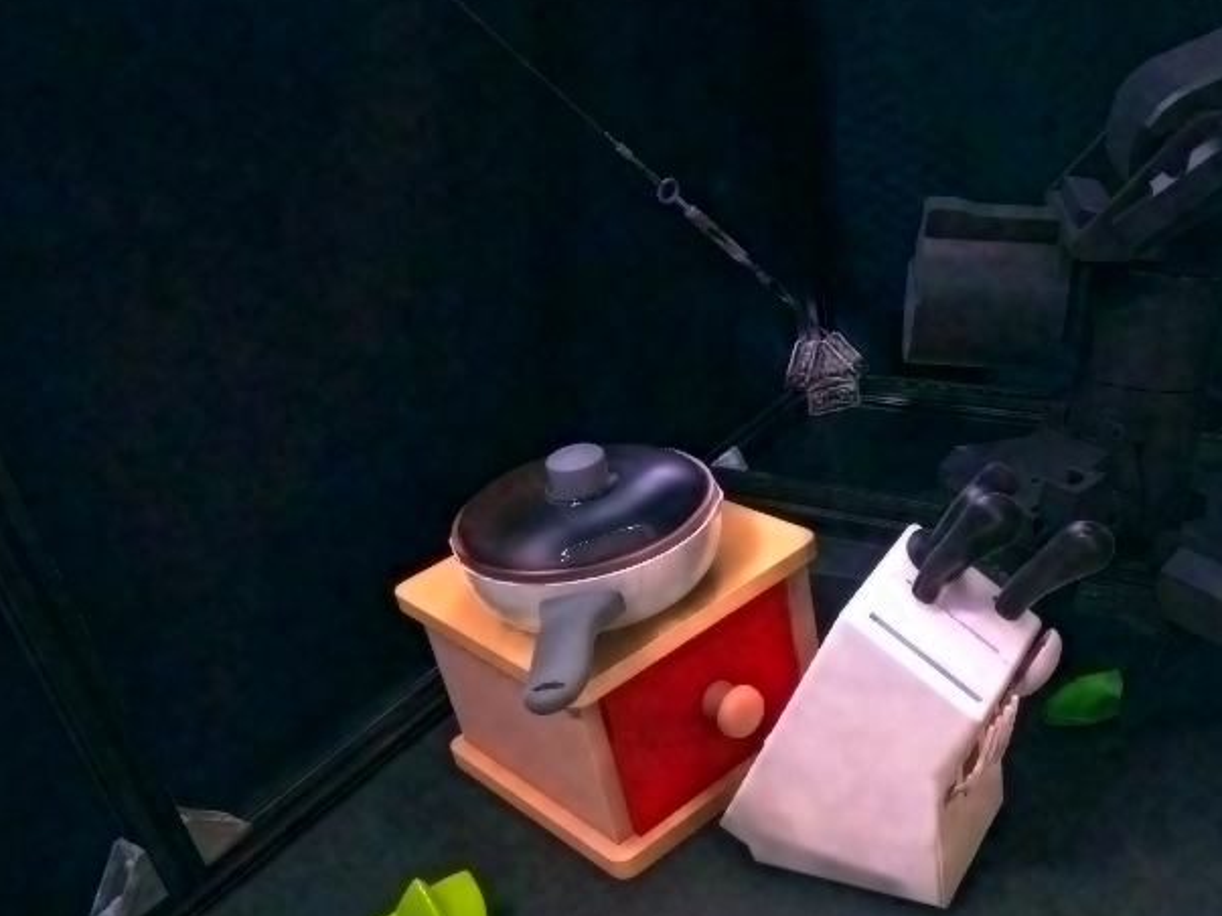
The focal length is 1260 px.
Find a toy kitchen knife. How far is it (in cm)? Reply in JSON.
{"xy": [983, 519], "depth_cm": 44.4}
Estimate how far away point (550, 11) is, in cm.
70.5
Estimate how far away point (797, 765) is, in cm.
51.5
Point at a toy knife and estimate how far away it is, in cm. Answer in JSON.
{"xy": [1073, 562], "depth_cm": 46.0}
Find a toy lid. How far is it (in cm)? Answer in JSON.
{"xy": [511, 529], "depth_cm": 53.7}
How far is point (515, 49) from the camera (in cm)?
69.0
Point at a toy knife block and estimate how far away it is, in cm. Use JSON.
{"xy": [827, 752], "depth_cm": 50.2}
